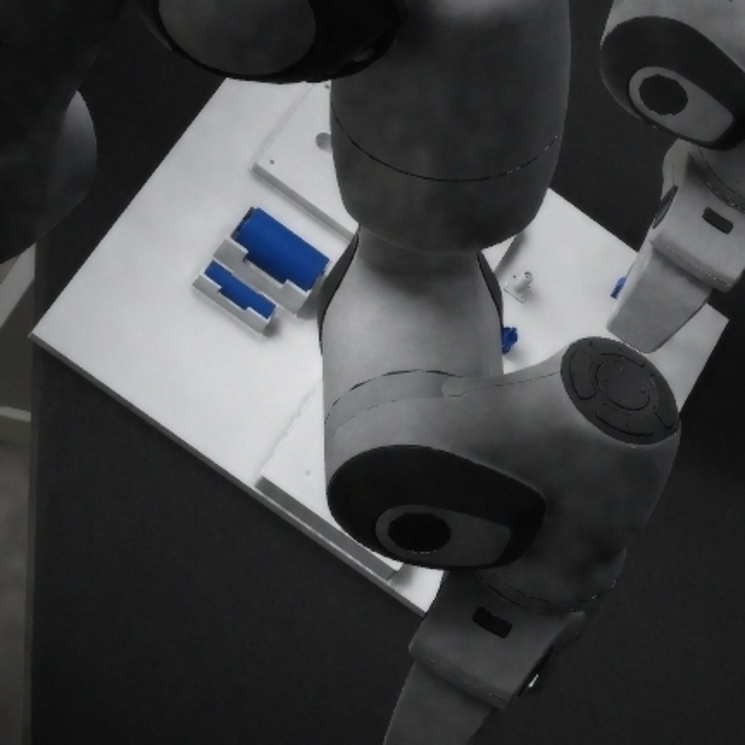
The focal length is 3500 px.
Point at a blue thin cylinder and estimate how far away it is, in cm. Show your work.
Pixel: (238, 290)
Edge pixels: (205, 269), (269, 315)
Size in pixels = √((269 - 205)² + (315 - 269)²) = 79 px
Real size ≈ 5.0 cm
Distance = focal length · real size / size in pixels = 3500 · 5.0 / 79 = 221.5 cm
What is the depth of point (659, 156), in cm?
255.6
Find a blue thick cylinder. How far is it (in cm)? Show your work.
Pixel: (295, 266)
Edge pixels: (240, 224), (316, 279)
Size in pixels = √((316 - 240)² + (279 - 224)²) = 94 px
Real size ≈ 6.2 cm
Distance = focal length · real size / size in pixels = 3500 · 6.2 / 94 = 230.9 cm
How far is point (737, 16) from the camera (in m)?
2.205
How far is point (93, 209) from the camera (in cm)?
225.6
